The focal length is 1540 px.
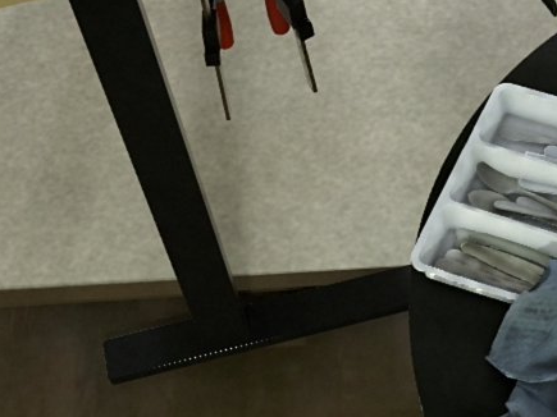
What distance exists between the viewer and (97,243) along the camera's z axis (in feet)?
9.218

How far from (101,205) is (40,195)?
0.124 metres

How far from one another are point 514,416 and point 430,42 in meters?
1.409

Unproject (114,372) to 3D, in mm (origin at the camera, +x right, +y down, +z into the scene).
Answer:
(-278, 280, 2638)

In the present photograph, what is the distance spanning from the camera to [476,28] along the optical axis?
9.697 feet

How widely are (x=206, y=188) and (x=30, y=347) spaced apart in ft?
1.407

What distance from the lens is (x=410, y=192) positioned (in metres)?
2.767

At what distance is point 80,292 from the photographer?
2755 millimetres

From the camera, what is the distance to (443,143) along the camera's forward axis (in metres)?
2.815

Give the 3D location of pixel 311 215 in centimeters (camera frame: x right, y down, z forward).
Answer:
(6.0, 1.3, 277.2)

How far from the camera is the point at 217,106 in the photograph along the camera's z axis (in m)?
2.945

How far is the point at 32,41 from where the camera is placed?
3.110 meters

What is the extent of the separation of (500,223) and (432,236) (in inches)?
3.21

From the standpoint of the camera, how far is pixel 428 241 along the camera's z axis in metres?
1.800

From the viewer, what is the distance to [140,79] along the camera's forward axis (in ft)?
6.720

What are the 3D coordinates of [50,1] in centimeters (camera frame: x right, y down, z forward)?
(-46.1, -42.0, 316.3)
